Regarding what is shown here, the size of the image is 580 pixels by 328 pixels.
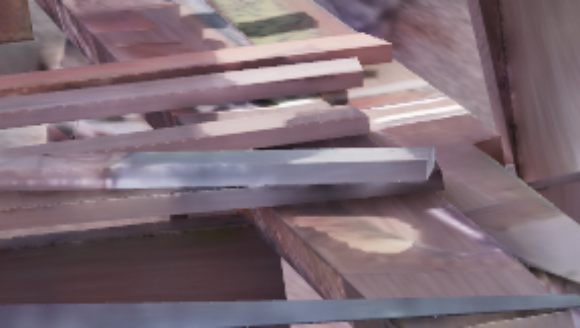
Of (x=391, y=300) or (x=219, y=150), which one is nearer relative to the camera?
(x=391, y=300)

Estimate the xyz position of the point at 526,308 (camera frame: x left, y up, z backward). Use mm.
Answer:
(-127, -78, -2029)

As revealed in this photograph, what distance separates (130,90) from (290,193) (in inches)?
10.97

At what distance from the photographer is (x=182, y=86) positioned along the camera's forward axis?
2515 mm

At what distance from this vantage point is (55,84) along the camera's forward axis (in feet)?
8.35

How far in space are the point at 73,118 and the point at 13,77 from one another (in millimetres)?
91

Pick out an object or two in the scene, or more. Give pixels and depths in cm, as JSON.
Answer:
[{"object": "wooden slat", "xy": [314, 79], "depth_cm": 251.7}]

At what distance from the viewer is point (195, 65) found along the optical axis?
2.56m

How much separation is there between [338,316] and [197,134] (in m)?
0.38

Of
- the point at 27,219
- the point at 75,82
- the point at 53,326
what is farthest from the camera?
the point at 75,82

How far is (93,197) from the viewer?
226.5cm

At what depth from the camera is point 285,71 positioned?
2532 mm

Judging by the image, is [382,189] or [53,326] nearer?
[53,326]

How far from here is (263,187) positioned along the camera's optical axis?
7.431 ft

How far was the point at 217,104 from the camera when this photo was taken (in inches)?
98.81

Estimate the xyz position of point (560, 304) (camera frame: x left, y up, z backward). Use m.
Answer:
(-0.146, -0.076, -2.035)

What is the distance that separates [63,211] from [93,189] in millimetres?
31

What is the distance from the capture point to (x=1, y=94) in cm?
253.9
